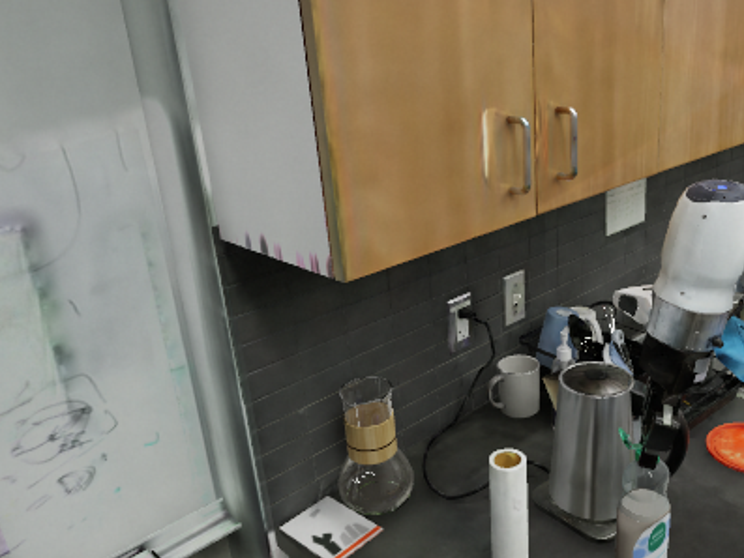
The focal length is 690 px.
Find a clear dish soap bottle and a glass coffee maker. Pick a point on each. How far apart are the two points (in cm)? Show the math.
Clear dish soap bottle: at (639, 536), depth ≈ 86.6 cm
Glass coffee maker: at (373, 454), depth ≈ 114.6 cm
Difference in the image plane ≈ 37.2 cm
Depth difference = 114.6 - 86.6 = 28.0 cm
Total distance = sqrt(difference in the image plane^2 + depth difference^2) = sqrt(37.2^2 + 28.0^2) = 46.6 cm
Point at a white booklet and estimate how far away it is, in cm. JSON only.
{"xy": [328, 528], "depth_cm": 114.1}
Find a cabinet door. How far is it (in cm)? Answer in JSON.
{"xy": [696, 58], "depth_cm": 126.0}
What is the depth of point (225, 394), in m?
1.10
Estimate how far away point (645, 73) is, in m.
1.15
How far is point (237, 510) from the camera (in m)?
1.22
